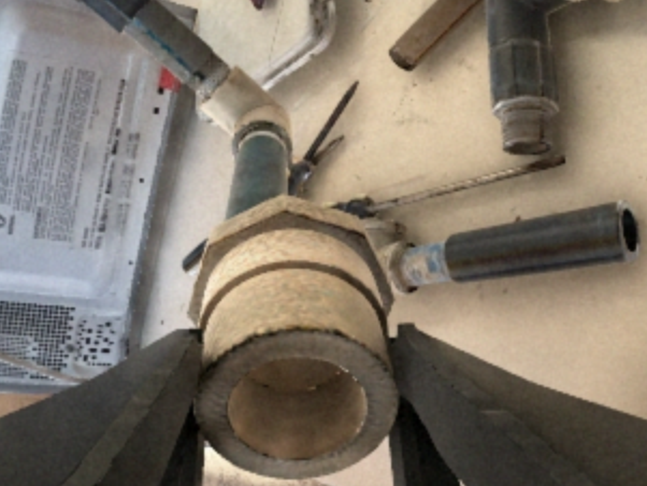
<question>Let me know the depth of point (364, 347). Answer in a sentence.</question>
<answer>Point (364, 347) sits 8.5 cm from the camera.</answer>
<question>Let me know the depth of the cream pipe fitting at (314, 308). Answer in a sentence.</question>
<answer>The cream pipe fitting at (314, 308) sits 8.8 cm from the camera.</answer>
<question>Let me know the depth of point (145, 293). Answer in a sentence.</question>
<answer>Point (145, 293) sits 69.4 cm from the camera.</answer>
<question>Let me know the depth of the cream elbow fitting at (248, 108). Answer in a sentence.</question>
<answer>The cream elbow fitting at (248, 108) sits 26.9 cm from the camera.</answer>
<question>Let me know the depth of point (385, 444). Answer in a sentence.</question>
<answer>Point (385, 444) sits 36.0 cm from the camera.</answer>
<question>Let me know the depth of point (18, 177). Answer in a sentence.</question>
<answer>Point (18, 177) sits 52.5 cm from the camera.</answer>
